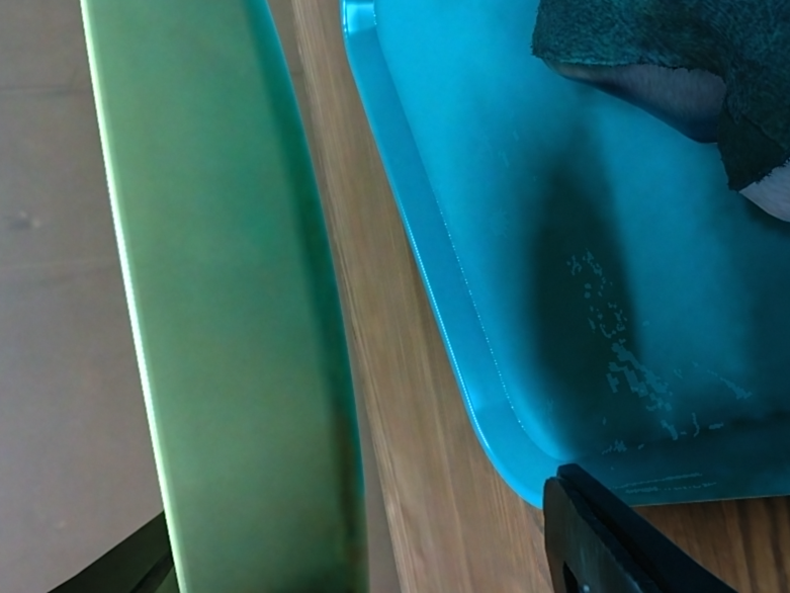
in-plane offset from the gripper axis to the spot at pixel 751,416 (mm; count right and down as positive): +92, +29
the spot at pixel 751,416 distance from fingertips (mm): 114
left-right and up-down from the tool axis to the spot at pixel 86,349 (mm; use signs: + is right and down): -241, +169
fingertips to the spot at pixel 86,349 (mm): 433
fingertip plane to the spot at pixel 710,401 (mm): 72
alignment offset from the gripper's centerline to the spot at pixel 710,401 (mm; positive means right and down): +87, +33
